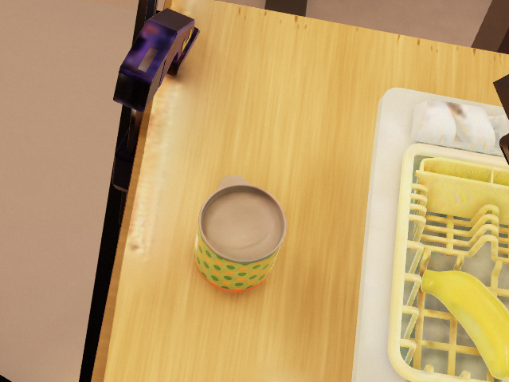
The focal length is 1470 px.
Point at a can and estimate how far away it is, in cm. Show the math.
Position in the image: (224, 248)
Endpoints: (216, 287), (257, 186)
Apparent size = √((257 − 216)² + (287 − 186)²) = 109 px
Physical size ≈ 8.1 cm
Depth = focal length × physical size ÷ apparent size = 1470 × 8.1 ÷ 109 = 109.2 cm
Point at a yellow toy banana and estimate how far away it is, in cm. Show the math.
Position in the image: (474, 298)
Endpoints: (463, 328), (499, 299)
Apparent size = √((499 − 463)² + (328 − 299)²) = 46 px
Physical size ≈ 3.3 cm
Depth = focal length × physical size ÷ apparent size = 1470 × 3.3 ÷ 46 = 105.5 cm
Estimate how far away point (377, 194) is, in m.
1.06
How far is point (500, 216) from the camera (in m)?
1.10
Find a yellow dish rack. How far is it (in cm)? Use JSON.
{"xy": [459, 171], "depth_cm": 109.0}
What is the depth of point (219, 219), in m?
1.06
